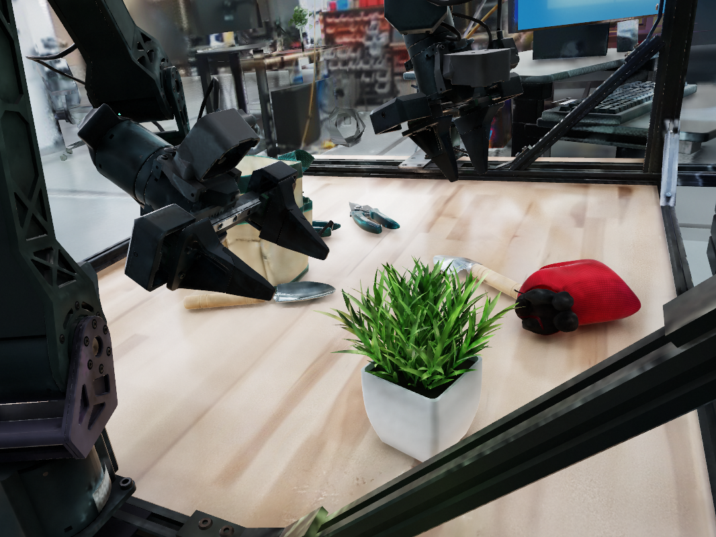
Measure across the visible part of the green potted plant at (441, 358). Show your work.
Physical size ≈ 12.6 cm
Endpoints: (390, 267), (474, 415)
Apparent size = √((474 - 390)² + (415 - 267)²) = 170 px
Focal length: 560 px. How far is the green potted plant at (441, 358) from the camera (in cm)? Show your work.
Depth = focal length × physical size / apparent size = 560 × 12.6 / 170 = 41.5 cm
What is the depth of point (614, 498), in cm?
36.5
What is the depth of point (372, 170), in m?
1.12
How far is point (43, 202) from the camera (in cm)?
31.4
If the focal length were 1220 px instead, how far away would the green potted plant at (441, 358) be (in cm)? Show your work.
Depth = focal length × physical size / apparent size = 1220 × 12.6 / 170 = 90.4 cm
